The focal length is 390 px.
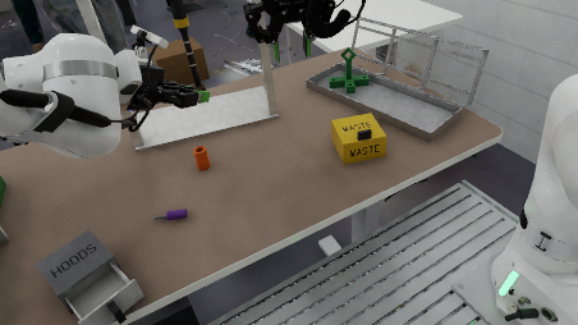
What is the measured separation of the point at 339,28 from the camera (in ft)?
1.757

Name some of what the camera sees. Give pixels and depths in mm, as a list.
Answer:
- grey container [429,115]: 901 mm
- grey box [81,261]: 622 mm
- stand [155,133]: 950 mm
- yellow box [363,137]: 772 mm

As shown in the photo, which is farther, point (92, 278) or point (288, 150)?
point (288, 150)

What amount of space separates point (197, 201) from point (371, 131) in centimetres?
36.6

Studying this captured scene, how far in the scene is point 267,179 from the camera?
2.605ft

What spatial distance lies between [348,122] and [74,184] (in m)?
0.590

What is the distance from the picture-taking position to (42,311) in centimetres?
62.0

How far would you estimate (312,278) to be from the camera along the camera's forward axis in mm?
786

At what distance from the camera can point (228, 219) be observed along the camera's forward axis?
722 mm

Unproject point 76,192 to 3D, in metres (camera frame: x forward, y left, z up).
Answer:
(0.824, 0.430, -0.057)

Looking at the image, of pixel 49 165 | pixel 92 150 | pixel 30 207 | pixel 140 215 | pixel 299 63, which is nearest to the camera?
pixel 92 150

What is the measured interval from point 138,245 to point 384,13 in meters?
1.394

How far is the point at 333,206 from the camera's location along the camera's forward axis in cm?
71.9

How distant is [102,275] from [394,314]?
1.622 feet

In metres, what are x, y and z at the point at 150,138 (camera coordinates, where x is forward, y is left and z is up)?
(0.935, 0.324, 0.060)

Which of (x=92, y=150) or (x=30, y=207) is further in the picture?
(x=30, y=207)

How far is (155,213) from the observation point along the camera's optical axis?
2.477 ft

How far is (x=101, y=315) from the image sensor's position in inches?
22.41
